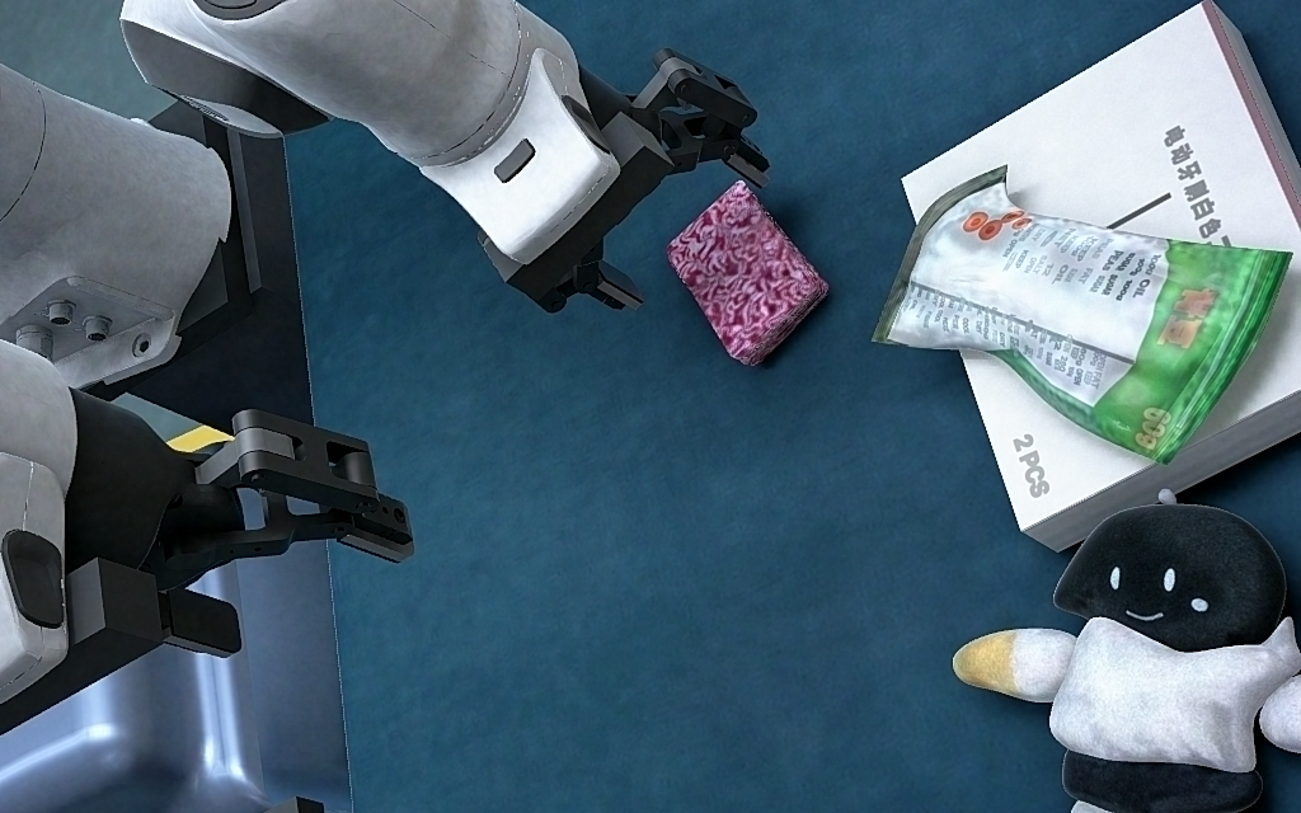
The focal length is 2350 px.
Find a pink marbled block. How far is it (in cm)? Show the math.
Pixel: (751, 258)
Edges: (700, 304), (786, 240)
Size in pixels = √((786 - 700)² + (304 - 240)²) = 107 px
Real size ≈ 5.8 cm
Distance = focal length × real size / size in pixels = 2350 × 5.8 / 107 = 127.4 cm
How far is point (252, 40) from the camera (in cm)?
97.1
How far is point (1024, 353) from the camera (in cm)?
106.2
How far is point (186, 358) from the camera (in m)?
1.532
